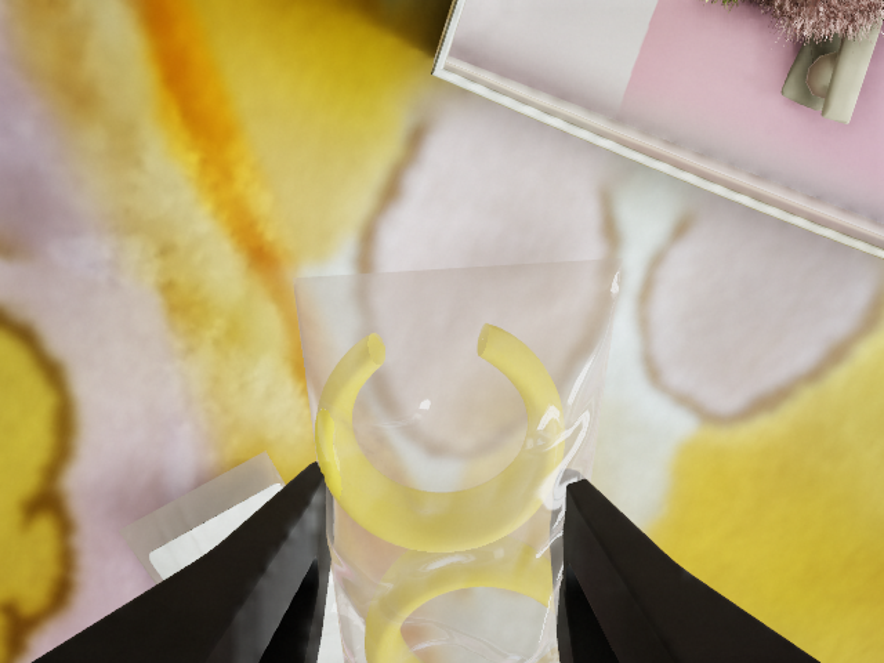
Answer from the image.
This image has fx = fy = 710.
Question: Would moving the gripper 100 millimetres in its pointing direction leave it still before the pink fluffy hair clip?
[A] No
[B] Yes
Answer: [A]

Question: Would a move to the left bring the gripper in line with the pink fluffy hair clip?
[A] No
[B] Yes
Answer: [A]

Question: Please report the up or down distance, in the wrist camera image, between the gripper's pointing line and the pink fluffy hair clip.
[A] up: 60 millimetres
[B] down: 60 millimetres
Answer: [A]

